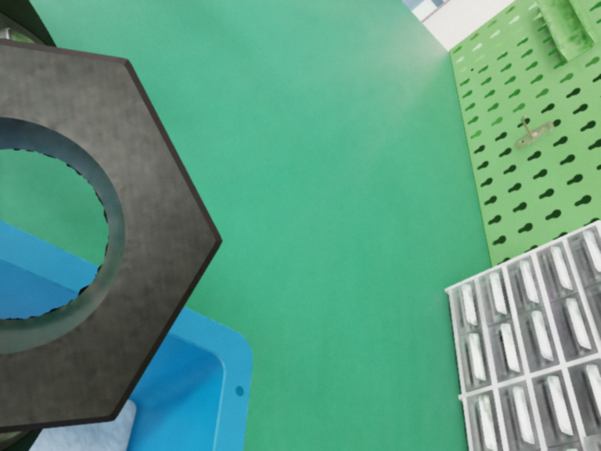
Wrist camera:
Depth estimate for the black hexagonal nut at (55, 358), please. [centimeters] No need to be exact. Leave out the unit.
12
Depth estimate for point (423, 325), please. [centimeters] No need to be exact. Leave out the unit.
68
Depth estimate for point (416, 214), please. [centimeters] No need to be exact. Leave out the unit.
82
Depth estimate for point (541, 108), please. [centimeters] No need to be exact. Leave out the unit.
104
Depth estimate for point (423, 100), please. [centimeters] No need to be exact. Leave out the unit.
108
